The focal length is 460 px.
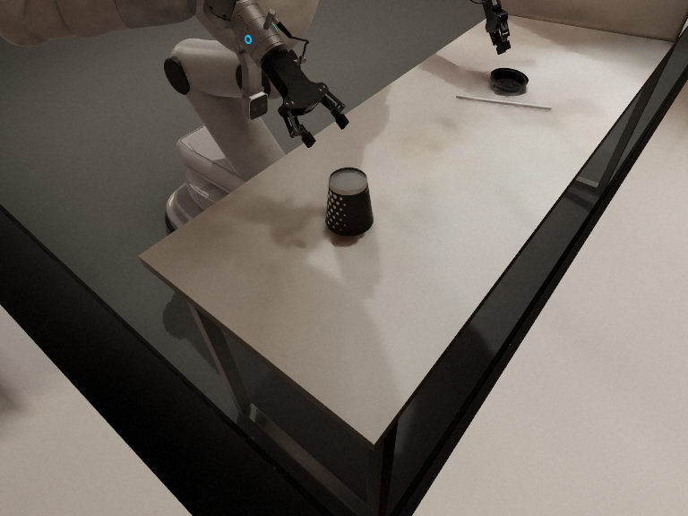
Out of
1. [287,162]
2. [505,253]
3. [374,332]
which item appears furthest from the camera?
[287,162]

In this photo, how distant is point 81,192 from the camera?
1.963 m

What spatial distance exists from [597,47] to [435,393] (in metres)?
1.052

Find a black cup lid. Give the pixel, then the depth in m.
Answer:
(512,75), 1.135 m

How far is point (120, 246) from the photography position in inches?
68.13

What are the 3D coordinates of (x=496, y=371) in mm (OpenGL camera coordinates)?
(442, -328, -1331)

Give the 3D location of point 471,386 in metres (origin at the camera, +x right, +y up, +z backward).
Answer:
(0.362, -0.364, -1.302)

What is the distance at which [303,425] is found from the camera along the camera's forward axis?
1241mm

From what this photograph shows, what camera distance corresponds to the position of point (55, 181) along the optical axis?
2.022 m

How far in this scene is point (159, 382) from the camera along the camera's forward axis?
1342 mm

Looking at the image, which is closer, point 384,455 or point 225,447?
point 384,455

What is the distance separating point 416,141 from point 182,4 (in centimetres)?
50.7

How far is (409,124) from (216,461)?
3.159ft

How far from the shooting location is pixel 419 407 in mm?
1266

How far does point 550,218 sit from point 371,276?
1285mm

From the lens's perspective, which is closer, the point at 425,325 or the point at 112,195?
the point at 425,325

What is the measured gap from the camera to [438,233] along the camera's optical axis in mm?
787

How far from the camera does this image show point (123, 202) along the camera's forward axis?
1905 mm
